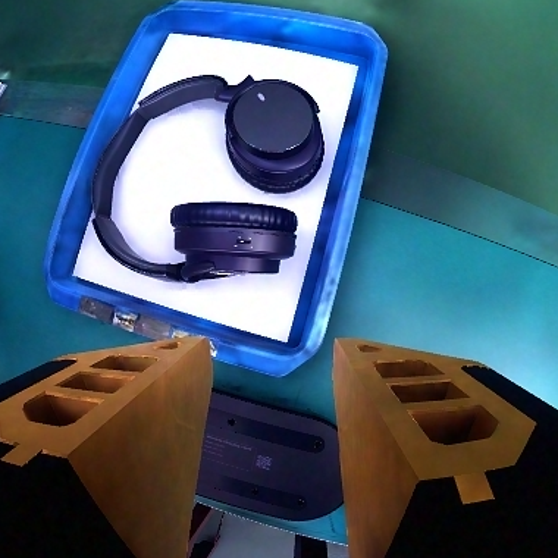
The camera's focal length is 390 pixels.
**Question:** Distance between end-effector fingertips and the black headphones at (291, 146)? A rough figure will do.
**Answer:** 8 in.

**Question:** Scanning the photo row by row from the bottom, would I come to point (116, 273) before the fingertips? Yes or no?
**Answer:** No.

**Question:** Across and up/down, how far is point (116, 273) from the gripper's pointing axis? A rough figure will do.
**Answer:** Left 6 in, down 3 in.

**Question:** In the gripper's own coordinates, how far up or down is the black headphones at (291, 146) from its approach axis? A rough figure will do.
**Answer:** Up 1 in.

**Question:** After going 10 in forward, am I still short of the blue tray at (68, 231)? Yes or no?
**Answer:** No.

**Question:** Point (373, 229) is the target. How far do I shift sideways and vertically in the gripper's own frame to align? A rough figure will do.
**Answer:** Right 3 in, down 2 in.

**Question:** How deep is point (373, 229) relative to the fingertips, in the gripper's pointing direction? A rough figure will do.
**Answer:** 9 in.

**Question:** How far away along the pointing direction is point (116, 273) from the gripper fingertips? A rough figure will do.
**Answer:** 8 in.

